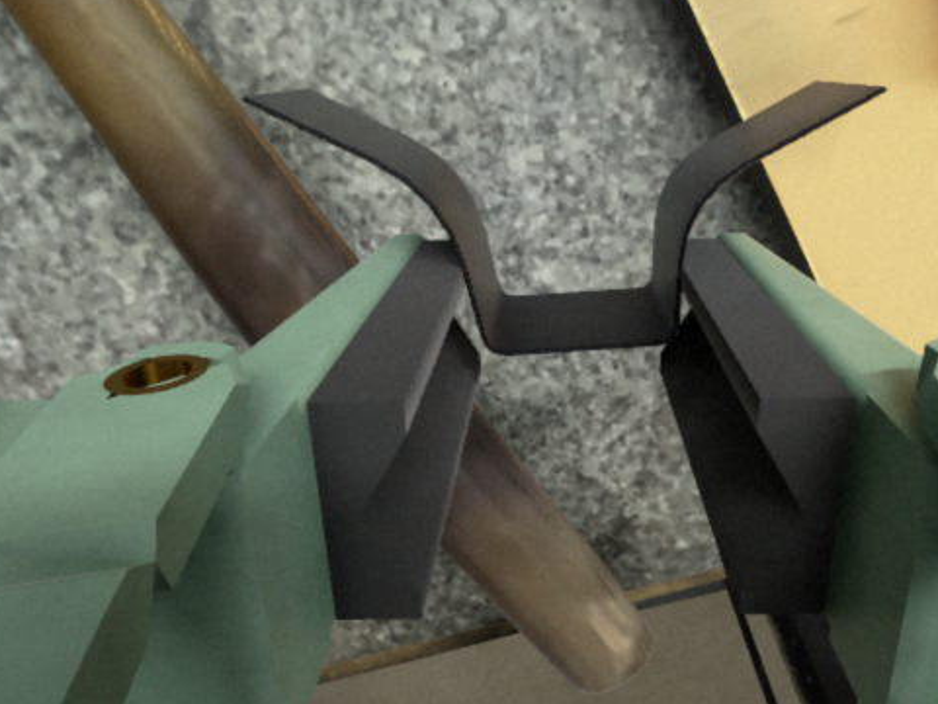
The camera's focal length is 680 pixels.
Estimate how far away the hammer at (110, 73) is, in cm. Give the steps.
Actual span ≈ 2.7 cm
Opposite edges: (74, 102), (177, 23)
Apparent span = √((177 − 74)² + (102 − 23)²) = 130 px
Distance = focal length × actual span ÷ apparent span = 680 × 2.7 ÷ 130 = 14.1 cm
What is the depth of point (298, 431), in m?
0.05
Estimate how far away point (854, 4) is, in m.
0.15
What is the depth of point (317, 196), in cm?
17.3
